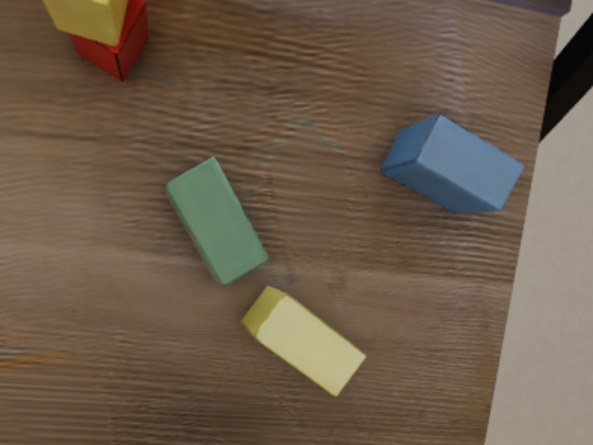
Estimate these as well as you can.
1. From the camera, how far is the spot at pixel (165, 82)?
1: 9.2 cm
2: 26.6 cm
3: 13.1 cm
4: 18.7 cm
4
2. Depth of the long yellow block at pixel (334, 368) from the viewer?
1: 5.2 cm
2: 10.0 cm
3: 19.1 cm
4: 2.7 cm
3
3. Camera-wise, the spot at pixel (542, 107) or the red cube at pixel (124, 62), which is closer?
1: the red cube at pixel (124, 62)
2: the spot at pixel (542, 107)
1
4. Which is closest to the camera between the spot at pixel (178, 56) and the blue block at pixel (460, 186)?
1: the spot at pixel (178, 56)
2: the blue block at pixel (460, 186)
1
5. The long green block at pixel (222, 252) is how far from the long yellow block at pixel (334, 368)?
1: 5.2 cm
2: 9.0 cm
3: 3.0 cm
2
6. Of the spot at pixel (269, 328) and the spot at pixel (527, 12), which one is farther from the camera?
1: the spot at pixel (269, 328)
2: the spot at pixel (527, 12)
2
7. how far away is the long green block at pixel (222, 252) from the camera in this shot
1: 16.7 cm
2: 8.5 cm
1
